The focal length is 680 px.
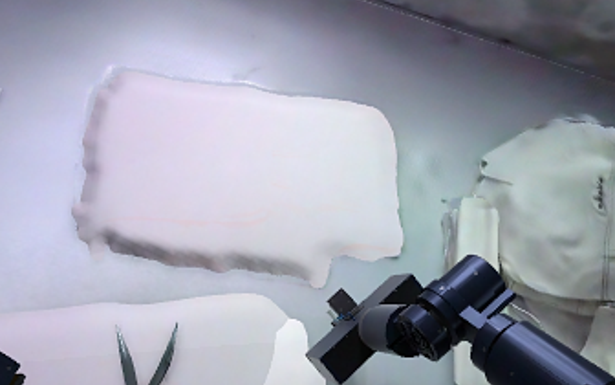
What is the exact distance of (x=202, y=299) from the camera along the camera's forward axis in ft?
3.406

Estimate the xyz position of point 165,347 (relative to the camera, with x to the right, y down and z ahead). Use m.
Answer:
(-0.188, 0.212, 0.972)

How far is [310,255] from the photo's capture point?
1.103 meters

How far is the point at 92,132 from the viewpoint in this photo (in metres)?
1.165

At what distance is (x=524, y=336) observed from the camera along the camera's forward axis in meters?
0.616

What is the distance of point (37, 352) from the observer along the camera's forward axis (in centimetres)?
93.7

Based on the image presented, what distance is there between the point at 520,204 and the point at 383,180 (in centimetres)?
25.4

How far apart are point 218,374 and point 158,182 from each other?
326mm

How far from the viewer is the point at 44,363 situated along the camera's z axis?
930mm

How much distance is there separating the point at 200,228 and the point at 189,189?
7.3 cm

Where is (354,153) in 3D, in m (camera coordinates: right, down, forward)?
(0.090, -0.072, 1.243)

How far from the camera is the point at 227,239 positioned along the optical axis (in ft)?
3.558

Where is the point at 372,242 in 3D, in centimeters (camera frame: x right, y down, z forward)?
(11.4, 8.5, 115.0)

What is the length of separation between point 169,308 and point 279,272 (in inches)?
6.82

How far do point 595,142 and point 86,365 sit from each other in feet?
3.009

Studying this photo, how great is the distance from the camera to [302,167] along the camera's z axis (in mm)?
1196

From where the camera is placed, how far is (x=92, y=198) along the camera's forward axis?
108.8 cm

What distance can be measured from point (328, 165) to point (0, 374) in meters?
0.615
